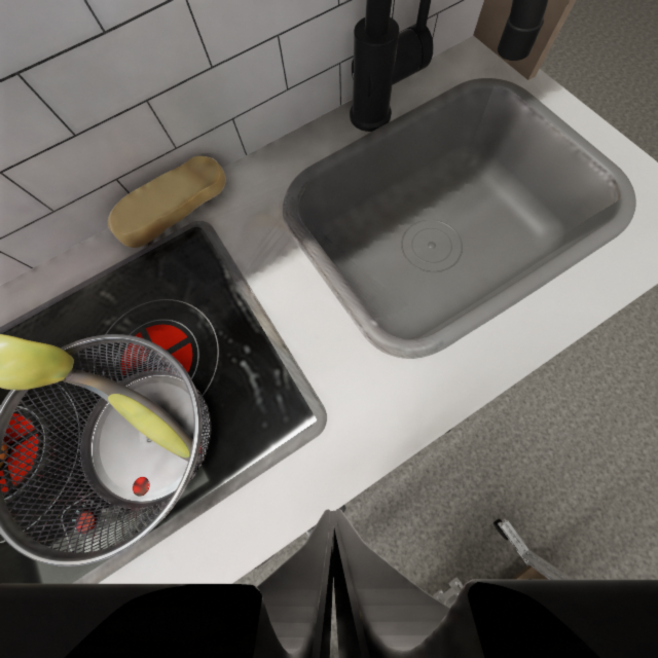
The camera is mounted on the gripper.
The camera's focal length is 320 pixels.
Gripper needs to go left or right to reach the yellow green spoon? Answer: left
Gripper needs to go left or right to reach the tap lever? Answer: right
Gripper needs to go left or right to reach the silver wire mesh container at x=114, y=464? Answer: left
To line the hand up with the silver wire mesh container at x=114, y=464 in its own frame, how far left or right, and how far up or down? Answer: left: 13.8 centimeters / down: 5.5 centimeters
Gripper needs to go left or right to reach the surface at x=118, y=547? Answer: left
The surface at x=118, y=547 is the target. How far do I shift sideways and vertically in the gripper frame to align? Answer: left: 9.6 centimeters / down: 4.2 centimeters
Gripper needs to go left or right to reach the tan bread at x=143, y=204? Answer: left
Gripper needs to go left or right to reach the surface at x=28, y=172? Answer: left
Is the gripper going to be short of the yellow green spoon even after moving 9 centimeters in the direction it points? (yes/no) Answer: no
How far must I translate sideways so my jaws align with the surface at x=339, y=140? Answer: right: 0.8 centimeters
